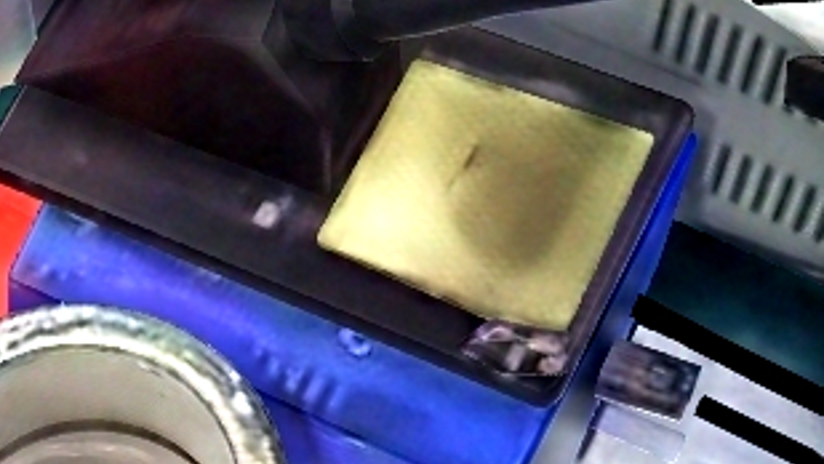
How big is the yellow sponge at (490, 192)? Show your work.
Physical size: about 6.4 cm
Edges: (371, 140), (607, 244)
Size in pixels = sqrt((607 - 371)^2 + (244 - 140)^2) = 258 px
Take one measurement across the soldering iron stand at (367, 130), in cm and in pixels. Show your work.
Physical size: about 15.8 cm
Edges: (59, 0), (637, 245)
Size in pixels = sqrt((637 - 59)^2 + (245 - 0)^2) = 628 px
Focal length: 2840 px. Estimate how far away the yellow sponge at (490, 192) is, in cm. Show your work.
Depth = focal length * physical size / size in pixels = 2840 * 6.4 / 258 = 70.4 cm
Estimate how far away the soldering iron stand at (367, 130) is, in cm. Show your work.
Depth = focal length * physical size / size in pixels = 2840 * 15.8 / 628 = 71.5 cm
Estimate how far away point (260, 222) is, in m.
0.70
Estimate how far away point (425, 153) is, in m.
0.70
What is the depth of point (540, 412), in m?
0.69
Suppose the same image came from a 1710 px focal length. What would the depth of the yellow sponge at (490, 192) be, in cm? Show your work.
Depth = focal length * physical size / size in pixels = 1710 * 6.4 / 258 = 42.4 cm
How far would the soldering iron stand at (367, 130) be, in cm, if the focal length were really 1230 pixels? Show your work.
Depth = focal length * physical size / size in pixels = 1230 * 15.8 / 628 = 30.9 cm
